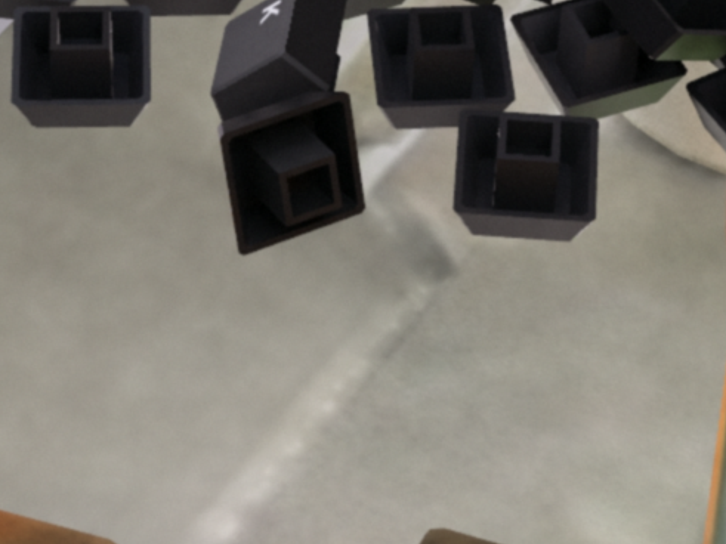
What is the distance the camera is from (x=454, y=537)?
0.385 metres

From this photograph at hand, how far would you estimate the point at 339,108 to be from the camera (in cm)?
41.9

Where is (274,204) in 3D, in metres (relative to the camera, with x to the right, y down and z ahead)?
(-0.011, -0.008, 0.417)

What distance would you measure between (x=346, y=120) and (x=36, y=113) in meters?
0.042

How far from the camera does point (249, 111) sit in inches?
16.90

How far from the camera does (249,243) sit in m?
0.421

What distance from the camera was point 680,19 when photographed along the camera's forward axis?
1.409ft

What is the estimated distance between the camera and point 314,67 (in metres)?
0.424

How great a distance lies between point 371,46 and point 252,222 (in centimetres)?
3.1

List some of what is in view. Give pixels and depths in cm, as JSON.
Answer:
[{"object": "black keycap", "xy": [438, 82], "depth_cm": 43.3}]

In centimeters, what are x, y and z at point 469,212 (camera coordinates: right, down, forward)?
(1.3, -0.8, 41.8)

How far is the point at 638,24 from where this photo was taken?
428mm

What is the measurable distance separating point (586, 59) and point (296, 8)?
38 millimetres

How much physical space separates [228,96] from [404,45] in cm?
2.8

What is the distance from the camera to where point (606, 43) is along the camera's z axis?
432 mm
